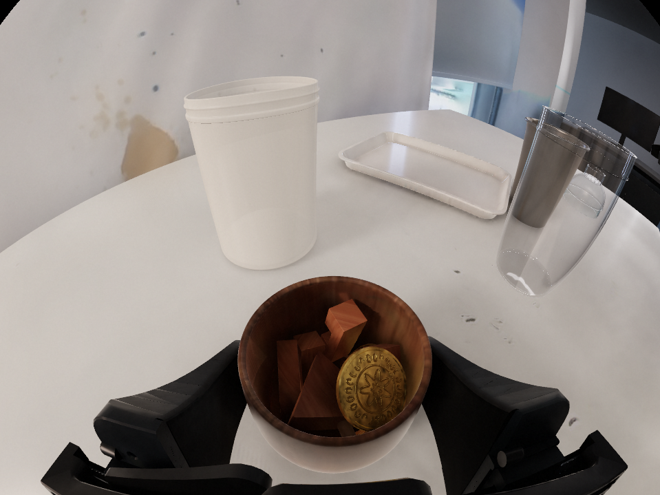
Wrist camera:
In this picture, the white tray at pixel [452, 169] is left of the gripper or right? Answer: right
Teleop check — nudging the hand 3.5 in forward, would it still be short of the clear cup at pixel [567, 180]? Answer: no
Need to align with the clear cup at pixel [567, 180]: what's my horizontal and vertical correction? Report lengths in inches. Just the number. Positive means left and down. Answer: (-6.3, -3.5)
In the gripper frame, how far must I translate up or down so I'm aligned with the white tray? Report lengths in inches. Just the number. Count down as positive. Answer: -4.3
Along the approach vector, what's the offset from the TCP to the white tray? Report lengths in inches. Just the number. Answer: 12.3
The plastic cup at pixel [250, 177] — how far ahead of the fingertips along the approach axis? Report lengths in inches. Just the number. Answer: 3.0
